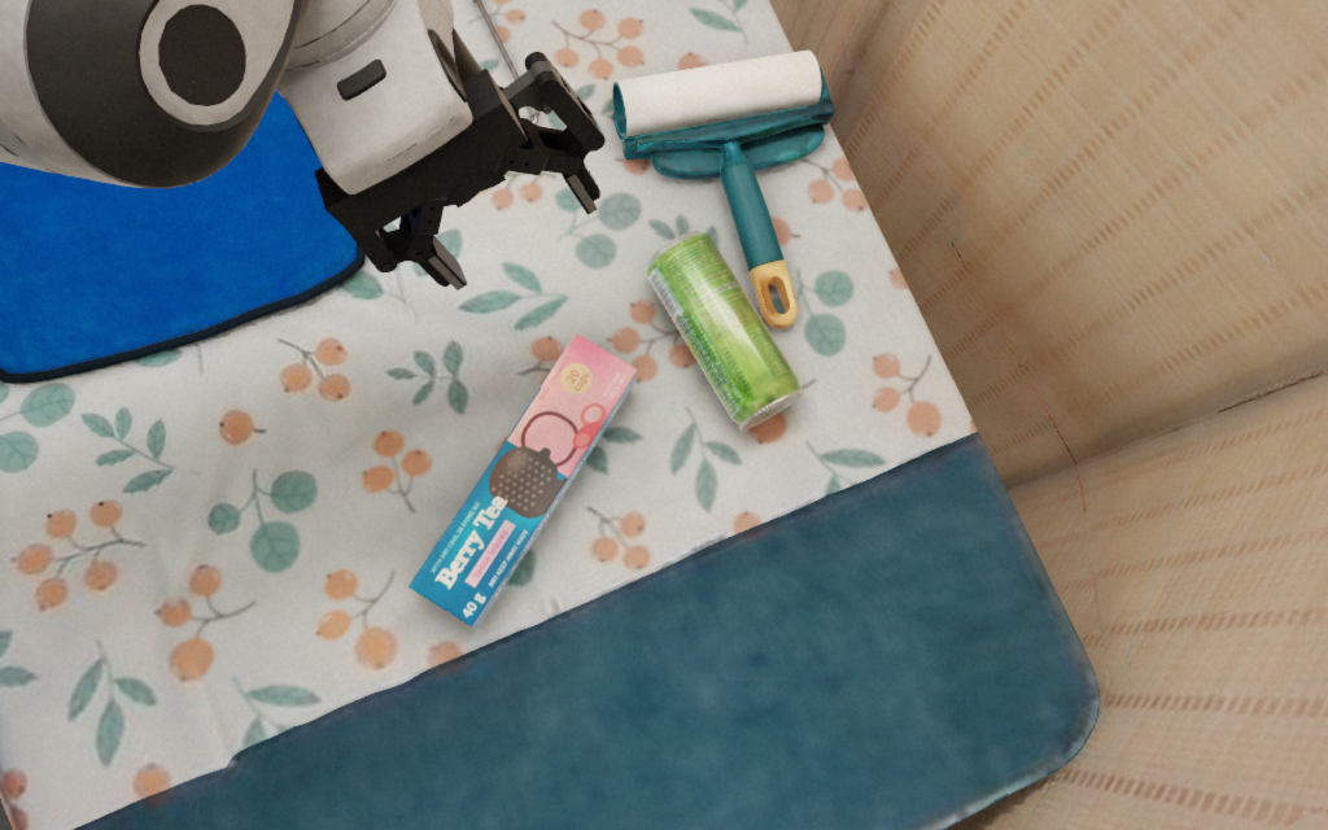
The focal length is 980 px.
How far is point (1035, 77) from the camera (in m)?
0.850
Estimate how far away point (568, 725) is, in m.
0.677
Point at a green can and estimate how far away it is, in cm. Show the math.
Position in the image: (719, 323)
Edge pixels: (670, 241), (774, 414)
Apparent size = sqrt((774 - 670)^2 + (414 - 241)^2) = 202 px
Actual size: about 15.1 cm
Distance = focal length * actual size / apparent size = 980 * 15.1 / 202 = 73.3 cm
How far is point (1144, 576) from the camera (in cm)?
81.1
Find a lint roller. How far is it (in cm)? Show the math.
Position in the image: (677, 123)
Edge pixels: (715, 65), (752, 285)
Apparent size = sqrt((752 - 715)^2 + (285 - 65)^2) = 223 px
Actual size: about 17.4 cm
Distance = focal length * actual size / apparent size = 980 * 17.4 / 223 = 76.5 cm
